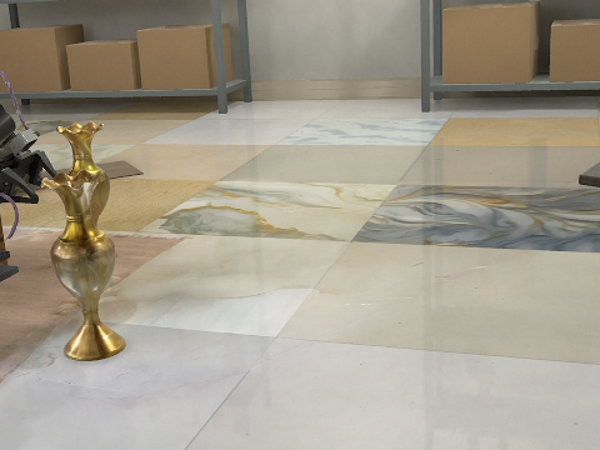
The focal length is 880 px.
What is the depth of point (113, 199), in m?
2.790
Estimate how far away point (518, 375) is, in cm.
144.0
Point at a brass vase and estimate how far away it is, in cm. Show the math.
Position in the image: (86, 274)
Edge pixels: (73, 176), (96, 359)
Size in pixels = sqrt((96 - 73)^2 + (359 - 176)^2) = 184 px
Actual size: about 33.9 cm
Depth = focal length * actual size / size in pixels = 880 * 33.9 / 184 = 162.1 cm
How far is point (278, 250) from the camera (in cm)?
216.7
